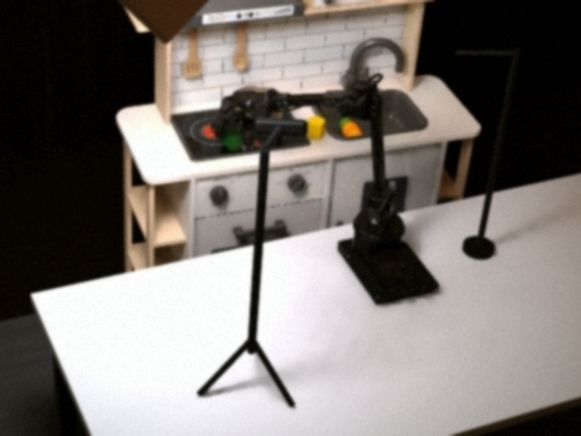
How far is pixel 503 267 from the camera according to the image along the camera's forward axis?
2.722m

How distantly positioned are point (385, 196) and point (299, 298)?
0.273 m

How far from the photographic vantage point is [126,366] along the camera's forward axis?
7.871ft

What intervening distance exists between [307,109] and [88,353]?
859 millimetres

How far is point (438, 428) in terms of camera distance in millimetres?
2325

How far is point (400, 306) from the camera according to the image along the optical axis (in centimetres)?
259.4

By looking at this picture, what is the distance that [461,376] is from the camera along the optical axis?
2.441m

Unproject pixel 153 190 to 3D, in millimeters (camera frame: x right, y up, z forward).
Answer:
(-295, 60, 2737)

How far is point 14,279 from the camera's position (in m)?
3.260

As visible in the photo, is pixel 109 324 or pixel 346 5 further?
pixel 346 5

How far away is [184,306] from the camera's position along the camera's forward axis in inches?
100.33

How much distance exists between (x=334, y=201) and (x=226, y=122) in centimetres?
34.5

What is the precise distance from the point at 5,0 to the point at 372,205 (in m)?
1.351

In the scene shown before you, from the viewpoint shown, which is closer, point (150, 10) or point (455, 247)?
point (150, 10)

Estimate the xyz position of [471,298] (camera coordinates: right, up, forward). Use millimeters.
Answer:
(373, -165, 2632)

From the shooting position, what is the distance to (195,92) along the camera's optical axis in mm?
2933

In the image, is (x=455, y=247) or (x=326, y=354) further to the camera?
(x=455, y=247)
